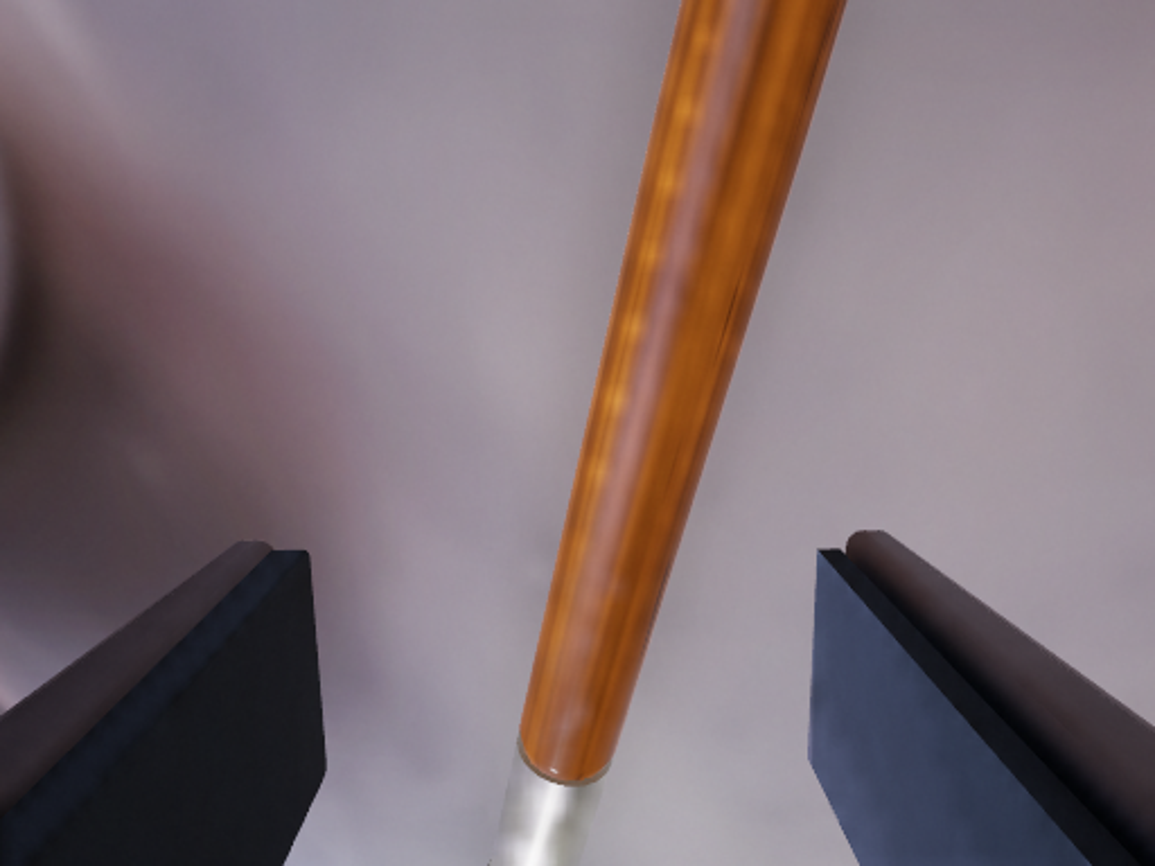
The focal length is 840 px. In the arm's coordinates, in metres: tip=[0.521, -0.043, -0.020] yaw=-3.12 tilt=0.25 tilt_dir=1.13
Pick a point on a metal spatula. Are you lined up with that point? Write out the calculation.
Metal spatula: at (684, 357)
Where the gripper would land: (607, 400)
Offset right in the image ≈ 0.011 m
Offset up in the image ≈ 0.008 m
Image right, in the arm's axes = (cos(yaw), sin(yaw)) = (cos(-3.12), sin(-3.12)) = (-1.000, -0.022)
Image up, in the arm's axes = (-sin(yaw), cos(yaw)) = (0.022, -1.000)
Move = offset right × image right + offset up × image up = 0.011 × (-1.000, -0.022) + 0.008 × (0.022, -1.000) = (-0.011, -0.008) m
Target = tip + move = (0.521, -0.043) + (-0.011, -0.008) = (0.510, -0.051) m
Length of the move = √((-0.011)² + (-0.008)²) = 0.014 m
Lined up (within 0.02 m)? 0.014 < 0.02, so yes
